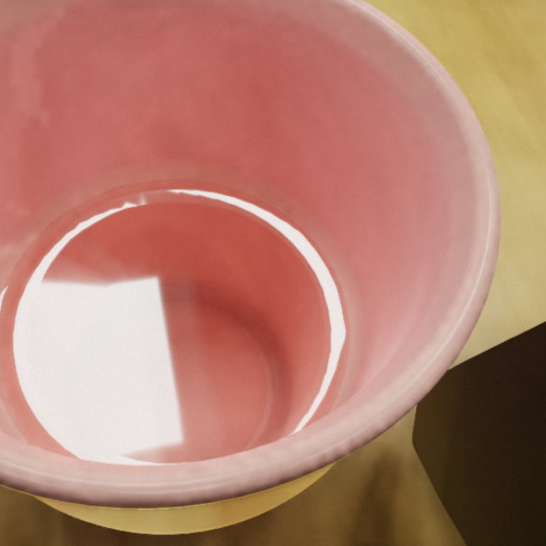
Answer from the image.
Which way and how far, horizontally and vertically, to line the fingers up with the spot at pixel (506, 108)? Report lengths in mm.
Answer:
right 75, then up 41
Which way and how far, horizontally and vertically, to line the fingers up with the spot at pixel (535, 227)? Report lengths in mm.
Answer:
right 73, then up 19
Which way and how far, horizontally and vertically, to line the fingers up with the spot at pixel (503, 309)? Report lengths in mm.
Answer:
right 61, then up 7
what is distance of the spot at pixel (506, 108) to the camera
Report lengths in mm. Just the number.
Answer:
152
Still short of the spot at pixel (503, 309) after the jaws advance 10 millimetres straight ahead? Return a boolean.
Answer:
true
